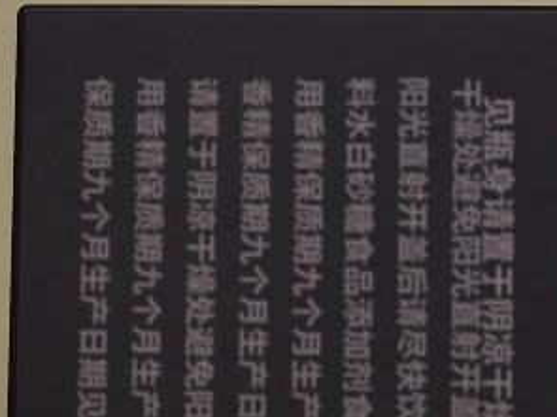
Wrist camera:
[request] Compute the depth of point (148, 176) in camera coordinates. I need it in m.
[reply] 0.091 m
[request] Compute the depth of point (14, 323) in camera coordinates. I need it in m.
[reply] 0.092 m
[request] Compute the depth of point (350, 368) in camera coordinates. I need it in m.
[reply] 0.090 m
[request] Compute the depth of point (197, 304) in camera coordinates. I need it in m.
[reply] 0.091 m
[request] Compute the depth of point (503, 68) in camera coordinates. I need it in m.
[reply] 0.090 m
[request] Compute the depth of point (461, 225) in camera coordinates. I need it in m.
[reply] 0.089 m
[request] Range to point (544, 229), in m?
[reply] 0.089 m
